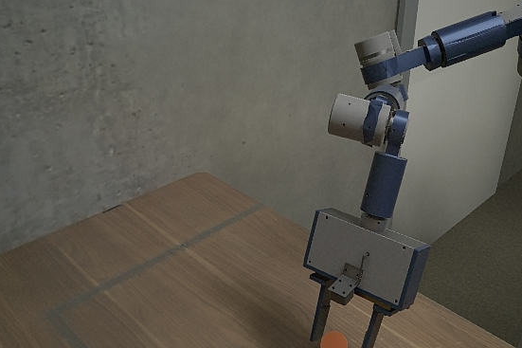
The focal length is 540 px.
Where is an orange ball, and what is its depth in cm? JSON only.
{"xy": [330, 344], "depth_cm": 81.5}
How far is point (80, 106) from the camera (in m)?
1.05
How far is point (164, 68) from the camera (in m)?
1.16
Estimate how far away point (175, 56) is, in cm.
117.4
